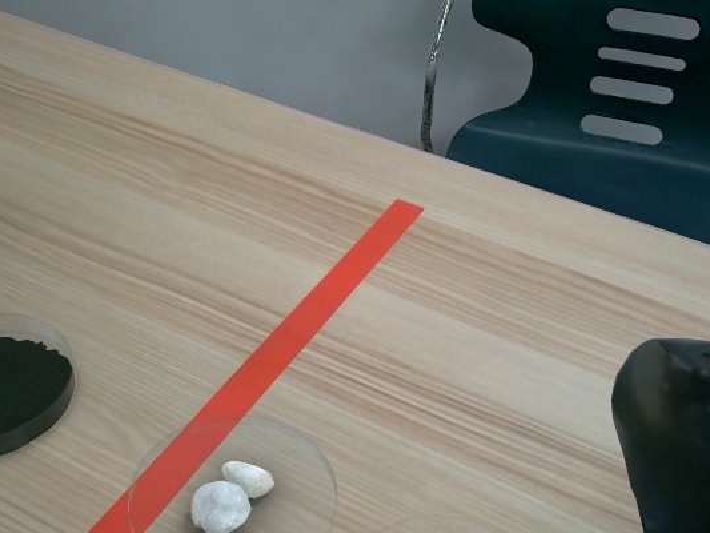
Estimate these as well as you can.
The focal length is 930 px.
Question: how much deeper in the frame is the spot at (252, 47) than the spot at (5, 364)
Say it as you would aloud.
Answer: thirty-three inches

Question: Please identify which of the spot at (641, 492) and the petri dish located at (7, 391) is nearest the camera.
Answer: the spot at (641, 492)

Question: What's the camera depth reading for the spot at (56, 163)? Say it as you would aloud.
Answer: twenty-four inches

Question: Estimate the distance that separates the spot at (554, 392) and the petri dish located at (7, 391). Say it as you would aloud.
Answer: eleven inches

